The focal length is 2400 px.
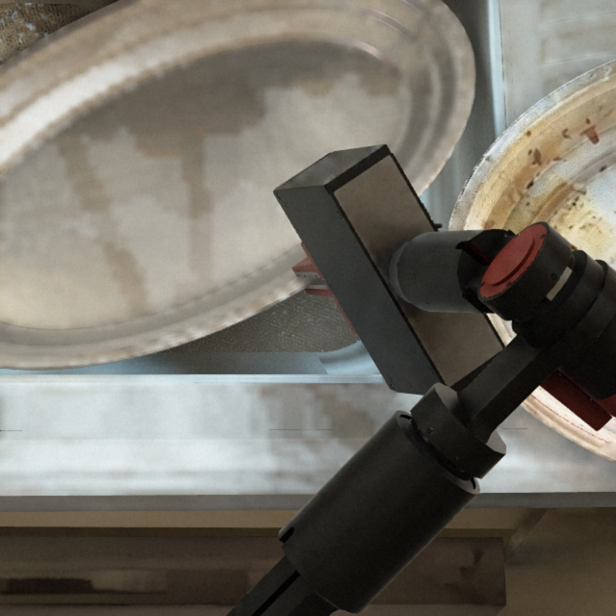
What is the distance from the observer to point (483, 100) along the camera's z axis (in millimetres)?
1558

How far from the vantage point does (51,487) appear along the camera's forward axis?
1.405 m

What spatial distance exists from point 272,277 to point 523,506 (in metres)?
0.210

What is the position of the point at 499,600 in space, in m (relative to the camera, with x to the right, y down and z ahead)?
(0.126, 0.193, 1.582)

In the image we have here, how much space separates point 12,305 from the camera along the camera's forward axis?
4.995ft

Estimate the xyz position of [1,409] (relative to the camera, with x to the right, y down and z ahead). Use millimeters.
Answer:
(-182, 60, 1426)

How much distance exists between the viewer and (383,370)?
1402 mm

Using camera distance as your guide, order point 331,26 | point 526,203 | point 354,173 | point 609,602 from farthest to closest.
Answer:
1. point 609,602
2. point 331,26
3. point 526,203
4. point 354,173

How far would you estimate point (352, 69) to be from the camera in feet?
5.291

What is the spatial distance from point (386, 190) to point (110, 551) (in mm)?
373

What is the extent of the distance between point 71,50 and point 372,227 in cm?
39.2

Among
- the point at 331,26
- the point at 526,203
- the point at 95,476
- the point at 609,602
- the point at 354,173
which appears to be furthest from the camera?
the point at 609,602

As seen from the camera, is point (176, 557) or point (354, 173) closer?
point (354, 173)

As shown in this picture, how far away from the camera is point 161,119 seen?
5.269 ft

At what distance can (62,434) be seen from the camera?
1.426 metres

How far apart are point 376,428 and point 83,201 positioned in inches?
10.42

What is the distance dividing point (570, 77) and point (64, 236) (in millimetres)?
343

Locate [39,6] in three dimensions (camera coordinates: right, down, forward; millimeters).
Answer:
(-184, -207, 1644)

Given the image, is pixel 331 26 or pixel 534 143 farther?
pixel 331 26

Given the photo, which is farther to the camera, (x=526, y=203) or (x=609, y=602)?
(x=609, y=602)

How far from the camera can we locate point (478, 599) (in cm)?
158.0

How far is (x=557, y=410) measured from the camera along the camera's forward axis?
144.2 cm

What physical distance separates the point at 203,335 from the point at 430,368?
0.591 feet
